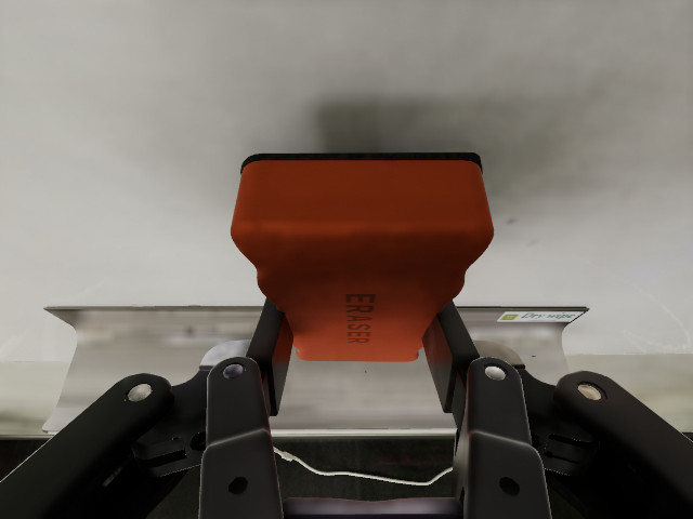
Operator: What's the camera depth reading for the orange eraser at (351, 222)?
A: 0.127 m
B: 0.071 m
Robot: B
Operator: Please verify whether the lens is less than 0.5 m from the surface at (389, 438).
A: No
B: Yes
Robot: A
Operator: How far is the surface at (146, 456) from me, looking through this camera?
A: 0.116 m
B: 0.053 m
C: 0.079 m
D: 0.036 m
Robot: C
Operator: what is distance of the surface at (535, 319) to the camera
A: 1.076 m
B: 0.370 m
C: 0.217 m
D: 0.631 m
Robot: C
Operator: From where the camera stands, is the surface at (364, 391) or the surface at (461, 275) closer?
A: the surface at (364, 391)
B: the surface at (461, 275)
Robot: B
